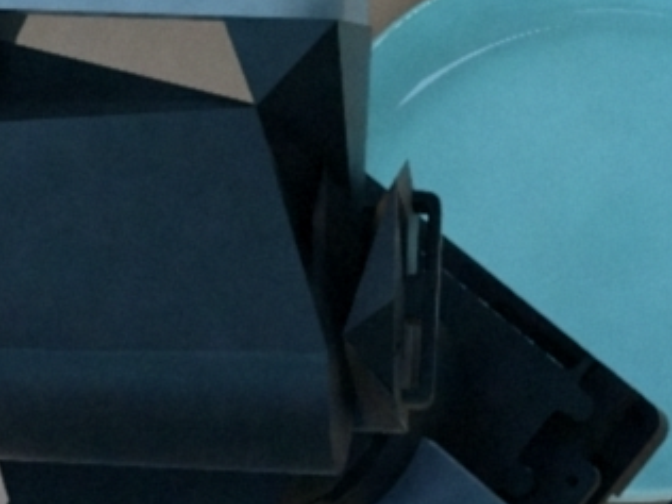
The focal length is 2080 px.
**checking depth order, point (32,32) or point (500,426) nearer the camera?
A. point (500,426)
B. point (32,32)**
A.

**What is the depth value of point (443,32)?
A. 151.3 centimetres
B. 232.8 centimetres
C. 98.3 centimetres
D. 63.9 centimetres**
D.

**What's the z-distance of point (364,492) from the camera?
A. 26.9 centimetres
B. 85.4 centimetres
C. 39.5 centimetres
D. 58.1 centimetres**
C.

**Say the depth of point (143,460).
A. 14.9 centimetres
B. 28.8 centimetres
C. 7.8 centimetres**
B.

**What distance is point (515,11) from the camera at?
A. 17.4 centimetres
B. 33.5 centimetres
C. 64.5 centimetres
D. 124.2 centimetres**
C.

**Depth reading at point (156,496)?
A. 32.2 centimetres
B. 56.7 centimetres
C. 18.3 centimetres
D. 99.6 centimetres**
A.

